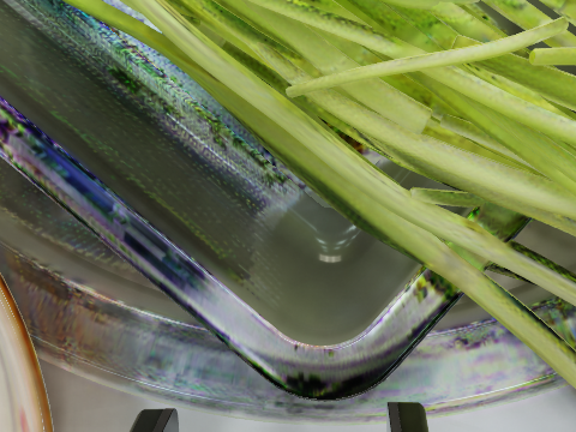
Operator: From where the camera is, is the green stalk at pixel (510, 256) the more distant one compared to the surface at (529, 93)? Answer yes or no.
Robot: yes
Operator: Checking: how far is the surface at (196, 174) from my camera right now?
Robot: 28 cm
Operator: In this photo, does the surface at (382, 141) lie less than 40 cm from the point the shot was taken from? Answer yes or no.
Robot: yes
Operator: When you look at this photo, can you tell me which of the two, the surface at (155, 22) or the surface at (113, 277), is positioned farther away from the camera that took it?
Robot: the surface at (113, 277)
